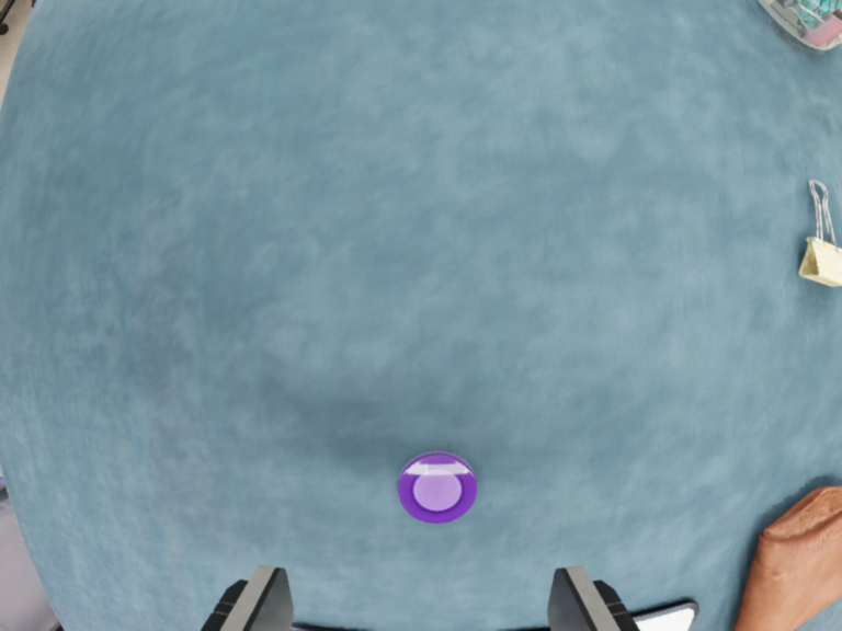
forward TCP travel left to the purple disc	5 cm
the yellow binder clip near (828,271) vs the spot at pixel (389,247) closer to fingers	the spot at pixel (389,247)
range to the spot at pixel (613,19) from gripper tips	23 cm
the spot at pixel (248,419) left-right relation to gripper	left
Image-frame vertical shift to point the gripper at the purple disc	up
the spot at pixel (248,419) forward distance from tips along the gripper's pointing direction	6 cm
